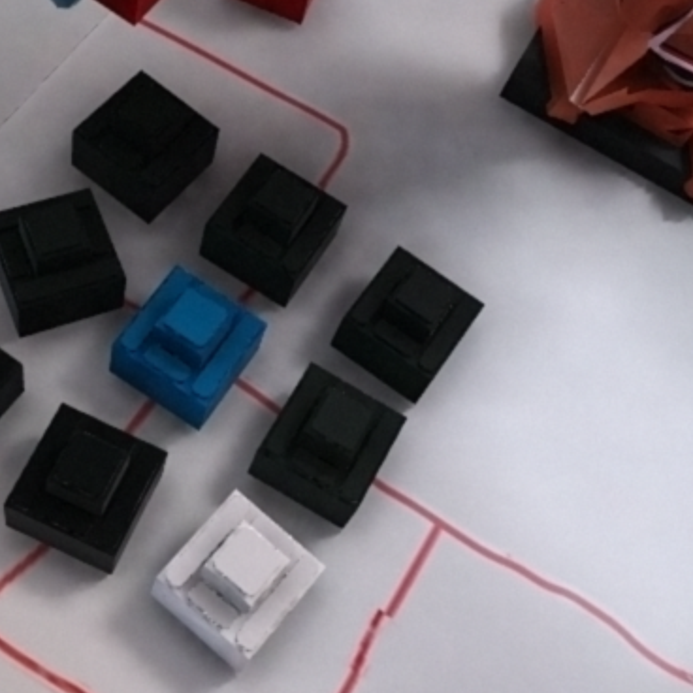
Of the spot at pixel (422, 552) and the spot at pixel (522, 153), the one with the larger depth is the spot at pixel (522, 153).
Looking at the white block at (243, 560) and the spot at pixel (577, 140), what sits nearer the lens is the white block at (243, 560).
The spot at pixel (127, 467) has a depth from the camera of 33.3 cm.
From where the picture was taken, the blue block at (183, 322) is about 34.1 cm away.
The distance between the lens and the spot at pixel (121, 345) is 34.6 cm.
